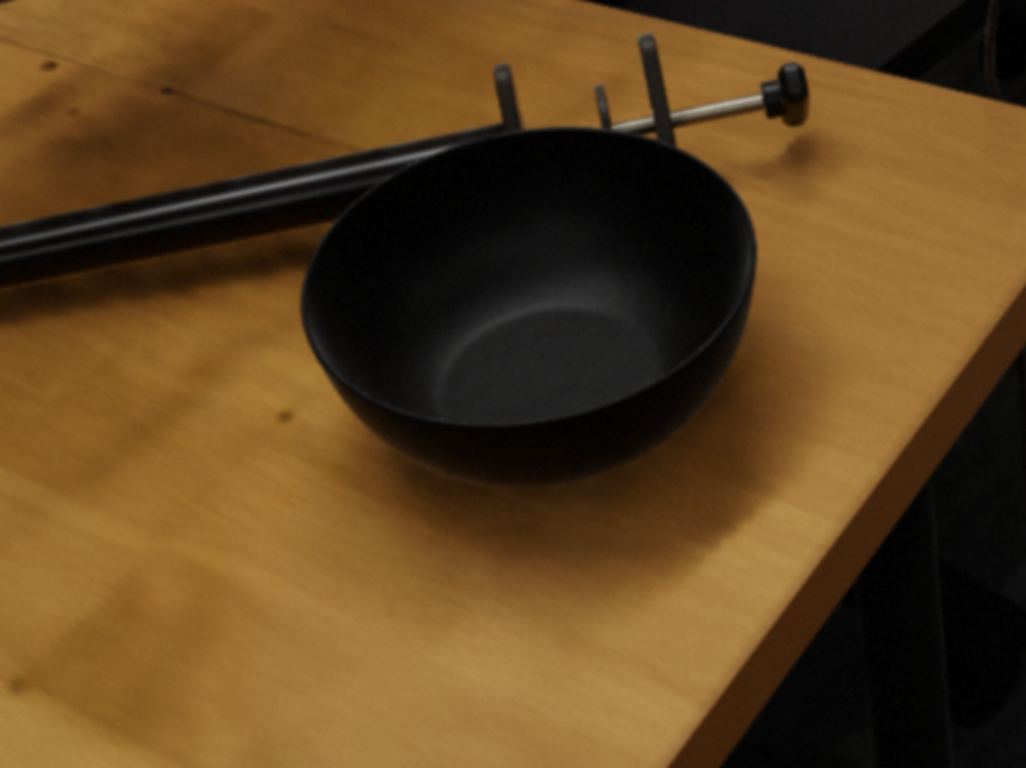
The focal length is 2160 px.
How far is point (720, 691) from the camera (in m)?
0.72
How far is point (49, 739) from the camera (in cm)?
75.1
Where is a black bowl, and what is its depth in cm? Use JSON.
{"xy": [494, 266], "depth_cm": 87.7}
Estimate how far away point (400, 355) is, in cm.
84.9
